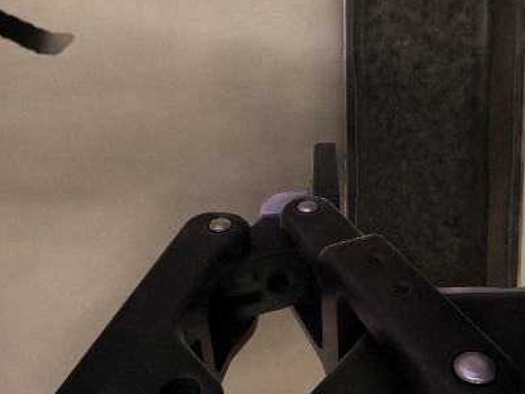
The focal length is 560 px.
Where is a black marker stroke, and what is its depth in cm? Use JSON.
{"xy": [42, 44], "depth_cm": 11.4}
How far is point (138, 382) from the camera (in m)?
0.077
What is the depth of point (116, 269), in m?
0.131
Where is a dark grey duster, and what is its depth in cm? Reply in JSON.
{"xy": [455, 16], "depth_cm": 17.1}
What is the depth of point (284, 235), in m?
0.121
